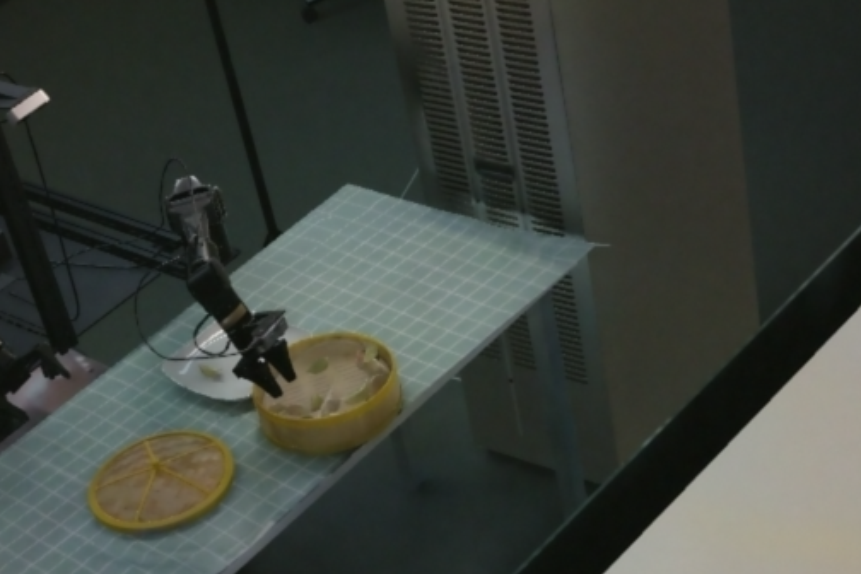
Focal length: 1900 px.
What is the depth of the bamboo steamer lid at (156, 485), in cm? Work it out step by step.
Real size ≈ 26.0 cm
Edges: (94, 517), (228, 449)
Size in pixels = sqrt((228 - 94)^2 + (517 - 449)^2) = 150 px
Distance = focal length * real size / size in pixels = 1900 * 26.0 / 150 = 329.3 cm
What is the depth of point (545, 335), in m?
3.680
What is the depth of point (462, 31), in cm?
363.0
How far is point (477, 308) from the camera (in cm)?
352.9
